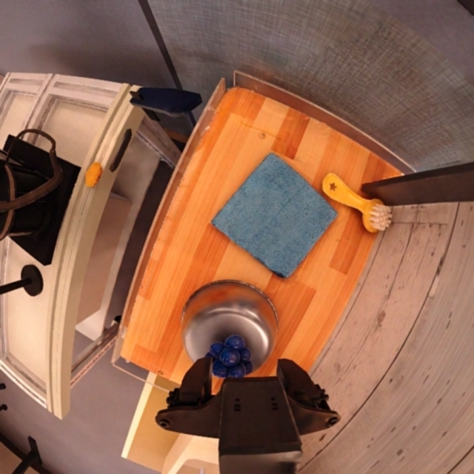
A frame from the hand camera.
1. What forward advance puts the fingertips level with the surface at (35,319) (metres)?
0.158
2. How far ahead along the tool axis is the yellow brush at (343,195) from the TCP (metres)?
0.100
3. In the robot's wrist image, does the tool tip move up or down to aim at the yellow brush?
up
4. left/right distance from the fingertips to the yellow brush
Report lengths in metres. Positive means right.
+0.122
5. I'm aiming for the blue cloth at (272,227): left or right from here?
right
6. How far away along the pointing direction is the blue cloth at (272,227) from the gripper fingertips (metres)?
0.096
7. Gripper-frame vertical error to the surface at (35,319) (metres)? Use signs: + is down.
+0.057
